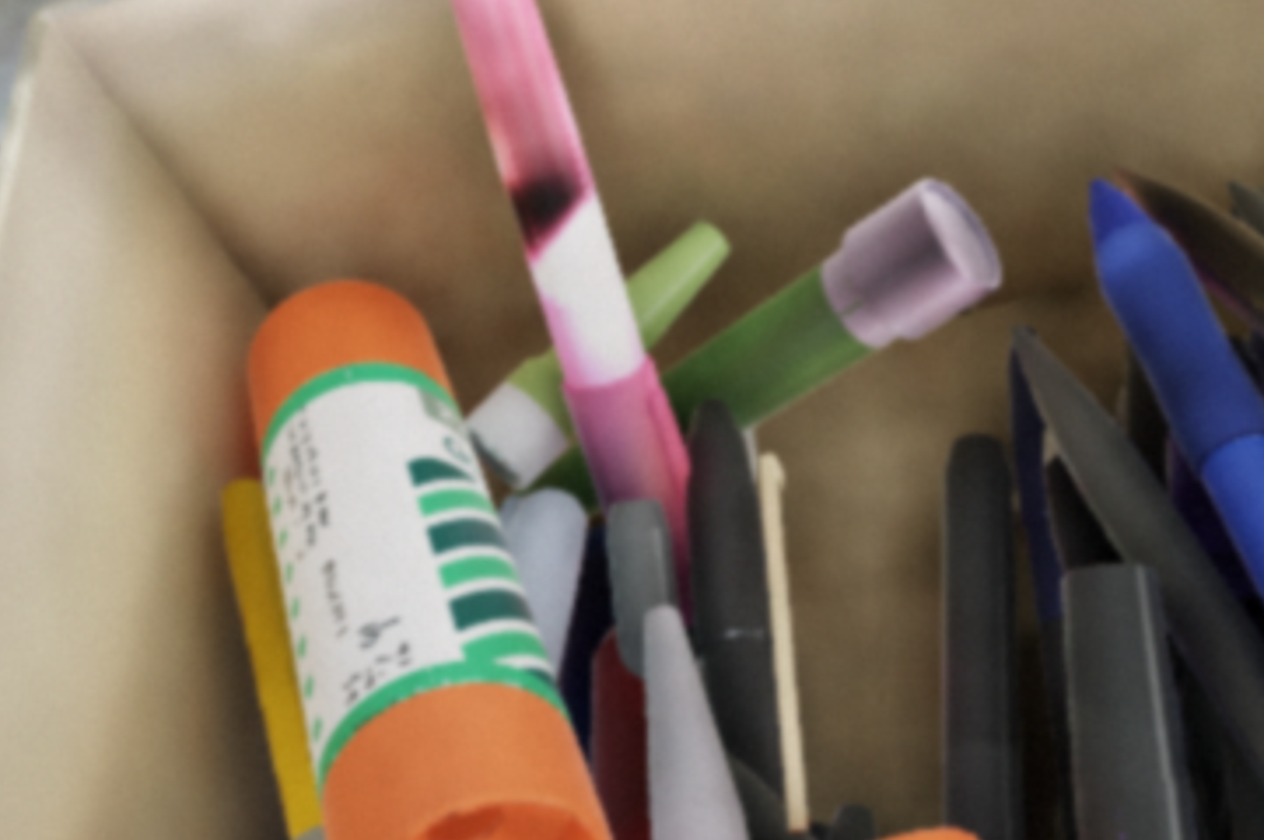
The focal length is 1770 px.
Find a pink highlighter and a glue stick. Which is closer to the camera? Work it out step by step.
Pink highlighter: at (579, 320), depth ≈ 22.0 cm
Glue stick: at (435, 687), depth ≈ 17.2 cm
Compare the depths: 17.2 < 22.0
Answer: glue stick
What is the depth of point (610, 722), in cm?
20.9
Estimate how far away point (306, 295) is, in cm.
24.0
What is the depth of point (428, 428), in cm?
21.4
